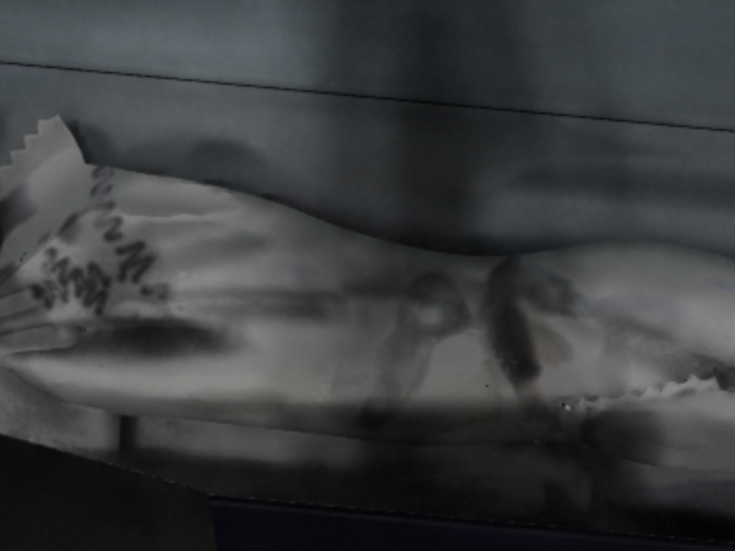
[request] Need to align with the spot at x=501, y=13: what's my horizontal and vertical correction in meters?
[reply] 0.002 metres left and 0.025 metres up, then it's aligned.
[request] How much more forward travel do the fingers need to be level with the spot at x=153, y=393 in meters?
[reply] About 0.031 metres, forward only.
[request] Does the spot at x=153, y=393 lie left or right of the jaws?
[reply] Confirmed: left.
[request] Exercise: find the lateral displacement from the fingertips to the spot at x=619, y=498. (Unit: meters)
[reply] Roughly 0.011 metres right.
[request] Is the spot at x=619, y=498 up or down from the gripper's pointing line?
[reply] In the end effector's frame, pointing straight at the spot at x=619, y=498 requires the gripper to move down.
